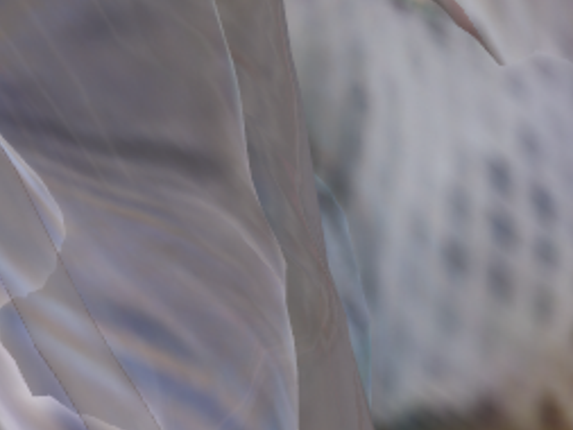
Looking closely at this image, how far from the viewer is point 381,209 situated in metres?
0.969

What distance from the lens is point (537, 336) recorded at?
0.963 m

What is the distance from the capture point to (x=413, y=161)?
96.6 centimetres

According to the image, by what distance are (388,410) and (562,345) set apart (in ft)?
0.163

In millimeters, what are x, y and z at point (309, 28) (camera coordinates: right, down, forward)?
(6, -49, 976)

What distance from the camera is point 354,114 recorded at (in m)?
0.970

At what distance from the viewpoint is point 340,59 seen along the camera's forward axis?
971mm

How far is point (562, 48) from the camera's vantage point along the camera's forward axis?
3.192ft

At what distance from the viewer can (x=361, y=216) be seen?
97.0cm

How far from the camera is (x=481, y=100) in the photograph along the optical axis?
0.967 meters

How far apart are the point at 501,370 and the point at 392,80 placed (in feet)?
0.263

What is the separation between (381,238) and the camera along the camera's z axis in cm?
96.9

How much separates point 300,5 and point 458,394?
0.110 meters

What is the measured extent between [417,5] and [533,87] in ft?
0.120

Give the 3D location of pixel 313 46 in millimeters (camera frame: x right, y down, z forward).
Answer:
(7, -44, 975)

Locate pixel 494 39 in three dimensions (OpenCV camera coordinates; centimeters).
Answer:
(5.4, -4.5, 96.6)
